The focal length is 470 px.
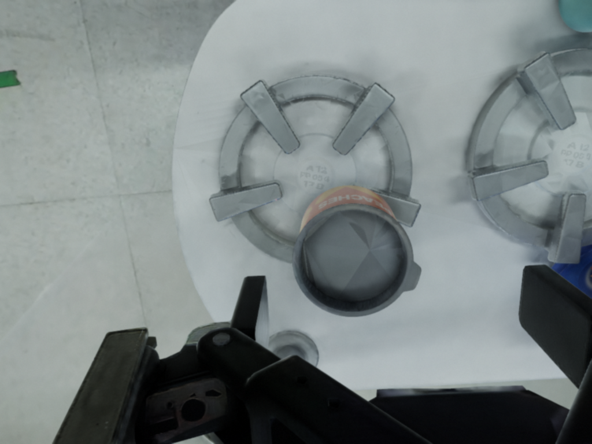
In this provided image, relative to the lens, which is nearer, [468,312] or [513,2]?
[513,2]

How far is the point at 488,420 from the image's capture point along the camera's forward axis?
85mm

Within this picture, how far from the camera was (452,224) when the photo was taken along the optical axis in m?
0.331

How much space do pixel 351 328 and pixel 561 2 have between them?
25.7 centimetres

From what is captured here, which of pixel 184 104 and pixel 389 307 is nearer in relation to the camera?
pixel 184 104

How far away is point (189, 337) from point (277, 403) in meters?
0.046

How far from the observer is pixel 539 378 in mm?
363

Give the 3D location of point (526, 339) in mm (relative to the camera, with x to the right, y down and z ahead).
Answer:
(176, 89, 354)

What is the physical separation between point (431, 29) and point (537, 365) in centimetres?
26.2

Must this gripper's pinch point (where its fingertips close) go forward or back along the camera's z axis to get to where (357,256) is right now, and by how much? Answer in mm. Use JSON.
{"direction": "forward", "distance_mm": 96}

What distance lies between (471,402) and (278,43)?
26.3cm

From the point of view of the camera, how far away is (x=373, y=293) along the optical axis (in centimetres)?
27.0

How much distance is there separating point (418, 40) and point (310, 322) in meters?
0.212

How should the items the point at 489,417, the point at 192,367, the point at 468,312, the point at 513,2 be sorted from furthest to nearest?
the point at 468,312 → the point at 513,2 → the point at 192,367 → the point at 489,417

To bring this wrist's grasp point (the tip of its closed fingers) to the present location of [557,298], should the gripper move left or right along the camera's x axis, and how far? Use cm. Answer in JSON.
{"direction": "right", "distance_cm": 4.2}

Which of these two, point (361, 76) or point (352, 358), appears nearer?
point (361, 76)

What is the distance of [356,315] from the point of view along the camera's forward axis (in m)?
0.262

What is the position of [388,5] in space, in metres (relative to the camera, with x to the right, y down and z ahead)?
(0.058, -0.136, 0.293)

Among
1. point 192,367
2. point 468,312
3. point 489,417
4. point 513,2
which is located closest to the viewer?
point 489,417

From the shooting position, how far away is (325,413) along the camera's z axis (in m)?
0.079

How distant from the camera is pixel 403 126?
1.028 ft

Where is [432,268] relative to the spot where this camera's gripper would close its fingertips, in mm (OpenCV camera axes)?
(68, 13, 173)

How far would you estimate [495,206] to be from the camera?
0.315 metres

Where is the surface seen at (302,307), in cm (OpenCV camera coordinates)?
(0.5, 6.5, 35.3)

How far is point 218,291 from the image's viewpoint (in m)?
0.352

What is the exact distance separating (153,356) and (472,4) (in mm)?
288

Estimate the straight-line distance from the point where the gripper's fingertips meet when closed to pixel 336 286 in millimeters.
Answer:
103
